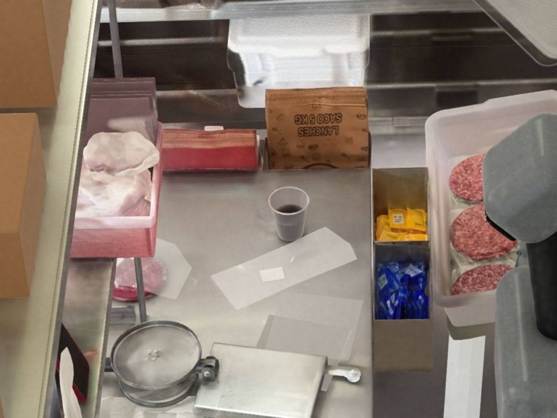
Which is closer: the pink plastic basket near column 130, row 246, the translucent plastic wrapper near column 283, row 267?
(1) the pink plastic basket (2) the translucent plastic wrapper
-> (1)
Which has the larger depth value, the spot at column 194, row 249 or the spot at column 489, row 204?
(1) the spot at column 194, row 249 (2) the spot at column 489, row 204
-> (1)
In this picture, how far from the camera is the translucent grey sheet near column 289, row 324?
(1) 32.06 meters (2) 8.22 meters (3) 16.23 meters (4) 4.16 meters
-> (4)
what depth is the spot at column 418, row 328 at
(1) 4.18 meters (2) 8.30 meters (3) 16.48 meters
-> (1)
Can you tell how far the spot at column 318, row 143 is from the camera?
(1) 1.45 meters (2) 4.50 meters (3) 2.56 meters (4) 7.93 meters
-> (2)
